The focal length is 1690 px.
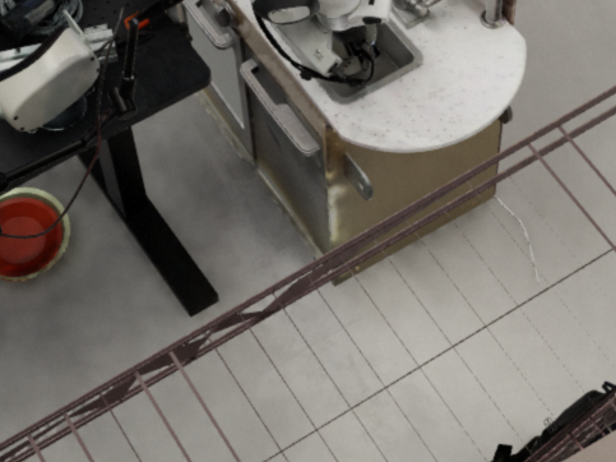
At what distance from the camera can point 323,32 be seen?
2.85 meters

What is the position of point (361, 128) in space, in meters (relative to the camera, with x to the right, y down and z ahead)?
(0.093, -0.178, 2.920)

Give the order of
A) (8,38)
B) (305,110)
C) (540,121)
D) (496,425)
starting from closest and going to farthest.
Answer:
(8,38)
(305,110)
(496,425)
(540,121)

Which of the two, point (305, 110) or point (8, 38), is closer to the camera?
point (8, 38)

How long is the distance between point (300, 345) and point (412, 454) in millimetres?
321

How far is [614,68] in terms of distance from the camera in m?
3.67

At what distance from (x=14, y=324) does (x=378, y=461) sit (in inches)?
31.05

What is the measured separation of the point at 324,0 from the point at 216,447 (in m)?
0.94

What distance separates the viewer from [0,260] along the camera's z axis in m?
3.45

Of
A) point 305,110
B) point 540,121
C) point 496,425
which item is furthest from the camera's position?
point 540,121

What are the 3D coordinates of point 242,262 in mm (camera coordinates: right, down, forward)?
(-133, 64, 3450)

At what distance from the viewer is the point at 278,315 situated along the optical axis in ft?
11.09

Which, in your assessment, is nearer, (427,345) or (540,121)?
(427,345)

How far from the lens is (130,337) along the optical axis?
3.37 metres

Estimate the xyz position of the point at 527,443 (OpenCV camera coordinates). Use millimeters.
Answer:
(416, 402, 3205)

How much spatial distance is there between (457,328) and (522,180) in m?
0.38

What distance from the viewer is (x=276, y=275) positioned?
3431mm

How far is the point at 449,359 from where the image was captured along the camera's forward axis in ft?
10.88

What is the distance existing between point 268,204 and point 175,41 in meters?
0.73

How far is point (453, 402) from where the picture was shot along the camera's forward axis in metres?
3.27

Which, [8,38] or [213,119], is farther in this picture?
[213,119]

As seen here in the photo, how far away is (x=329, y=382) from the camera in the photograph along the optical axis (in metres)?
3.30

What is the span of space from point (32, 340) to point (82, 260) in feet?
0.66
